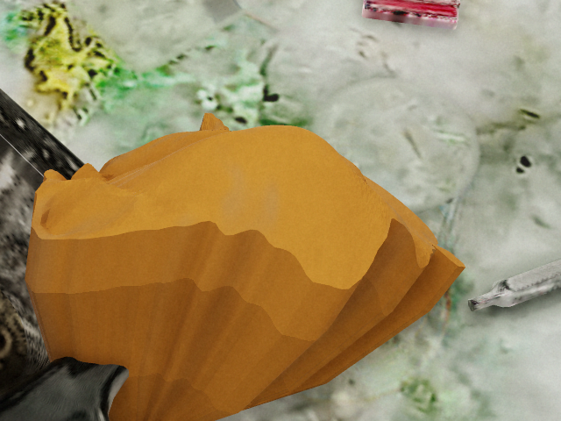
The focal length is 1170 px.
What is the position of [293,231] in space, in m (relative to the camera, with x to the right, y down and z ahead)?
(0.003, 0.005, 0.292)

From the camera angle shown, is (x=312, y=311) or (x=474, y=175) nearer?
(x=312, y=311)

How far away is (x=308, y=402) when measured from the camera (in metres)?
0.376

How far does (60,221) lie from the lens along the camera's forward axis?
0.309 meters

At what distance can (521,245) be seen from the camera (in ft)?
1.364

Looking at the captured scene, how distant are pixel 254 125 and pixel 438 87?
75 millimetres

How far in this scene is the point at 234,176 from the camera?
29.9 cm

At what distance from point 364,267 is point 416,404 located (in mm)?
99

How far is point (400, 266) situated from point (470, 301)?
8.2 centimetres

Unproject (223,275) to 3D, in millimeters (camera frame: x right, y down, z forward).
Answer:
(-15, 17, 297)

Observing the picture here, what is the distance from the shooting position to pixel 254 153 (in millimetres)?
303

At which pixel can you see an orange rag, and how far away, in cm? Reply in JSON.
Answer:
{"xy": [117, 260], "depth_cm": 29.9}

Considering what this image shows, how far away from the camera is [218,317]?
12.08 inches

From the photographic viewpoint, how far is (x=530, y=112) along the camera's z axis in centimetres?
45.0

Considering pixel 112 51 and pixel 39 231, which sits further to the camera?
pixel 112 51

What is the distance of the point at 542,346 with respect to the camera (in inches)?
15.50

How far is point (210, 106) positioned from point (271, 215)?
6.06 inches

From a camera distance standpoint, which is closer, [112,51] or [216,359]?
[216,359]
